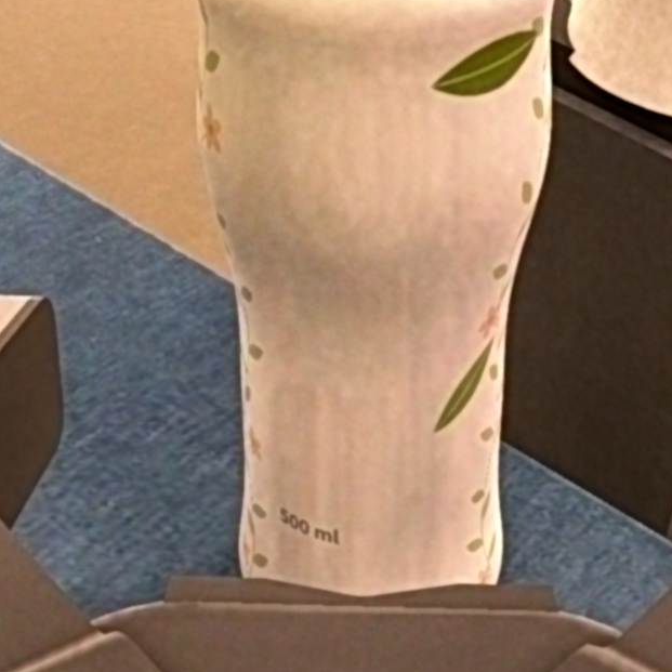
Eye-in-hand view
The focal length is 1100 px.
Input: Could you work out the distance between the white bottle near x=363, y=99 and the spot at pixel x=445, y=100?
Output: About 12 millimetres apart.
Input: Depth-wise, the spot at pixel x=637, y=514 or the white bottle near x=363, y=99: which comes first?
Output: The white bottle near x=363, y=99.
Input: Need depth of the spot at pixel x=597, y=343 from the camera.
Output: Its depth is about 525 millimetres.
